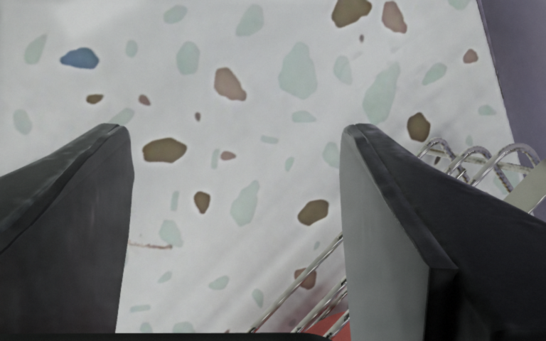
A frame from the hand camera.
Report the horizontal and vertical correction that brings the gripper in line with the spot at pixel (105, 9).
A. right 6.2cm, then up 2.8cm
B. right 6.2cm, then down 2.8cm
C. left 6.2cm, then up 2.8cm
D. left 6.2cm, then down 2.8cm
-> C
Compute the lateral displacement of the dish rack @ (532, 185) from the center of the fingertips.
A. left 11.0cm
B. right 11.0cm
-> B
Is the spot at pixel (68, 105) positioned less than 20cm from the arm's fingertips?
A. Yes
B. No
-> A
Estimate the straight-line distance from the gripper tips to the spot at pixel (530, 73).
A. 6.9cm
B. 70.9cm
C. 32.6cm
D. 15.0cm
-> C
What is the forward (approach-axis) distance from the jaw tips to the dish rack @ (532, 185)?
A. 5.7cm
B. 11.8cm
C. 2.7cm
-> B
Tool tip moves 10cm along its heading. Still short of the spot at pixel (105, 9) afterwards?
A. No
B. Yes
-> B
